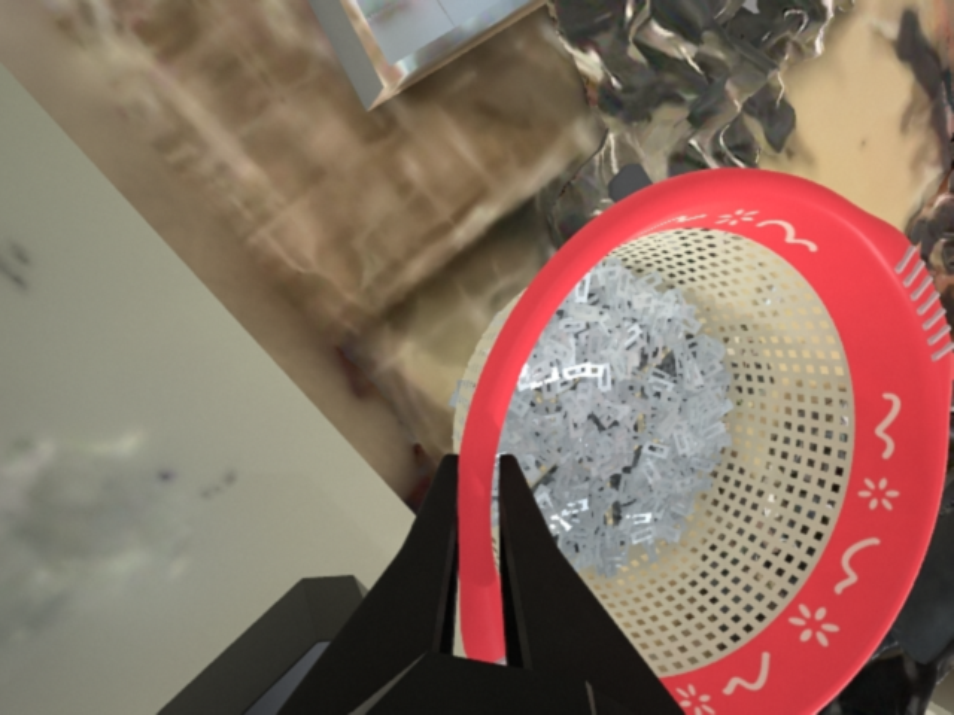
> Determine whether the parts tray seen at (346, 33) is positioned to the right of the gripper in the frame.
No
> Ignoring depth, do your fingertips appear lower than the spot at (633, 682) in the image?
No
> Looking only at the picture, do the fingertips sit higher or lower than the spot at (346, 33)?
Lower
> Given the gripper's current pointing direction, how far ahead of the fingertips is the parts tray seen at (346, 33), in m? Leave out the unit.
0.14
